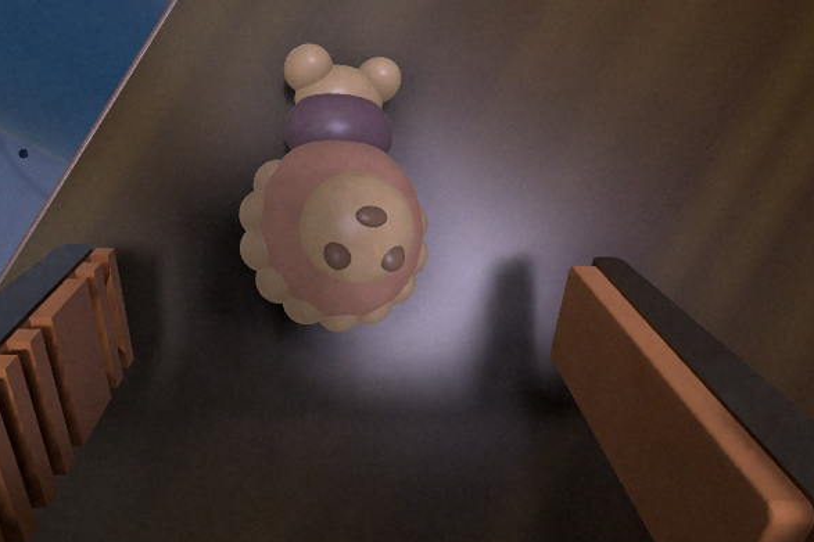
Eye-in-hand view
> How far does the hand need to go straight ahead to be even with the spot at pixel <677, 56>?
3.9 cm.
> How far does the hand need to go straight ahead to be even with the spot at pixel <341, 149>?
1.5 cm.
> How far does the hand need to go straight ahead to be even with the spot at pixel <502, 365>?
1.5 cm.
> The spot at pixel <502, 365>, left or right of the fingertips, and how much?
Right 2.6 cm.
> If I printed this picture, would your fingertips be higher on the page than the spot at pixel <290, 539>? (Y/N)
Y.
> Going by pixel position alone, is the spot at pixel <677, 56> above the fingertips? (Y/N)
Y.
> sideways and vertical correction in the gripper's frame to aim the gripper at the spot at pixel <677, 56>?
Right 5.8 cm, up 2.7 cm.
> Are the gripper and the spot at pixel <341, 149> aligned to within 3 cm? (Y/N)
Y.
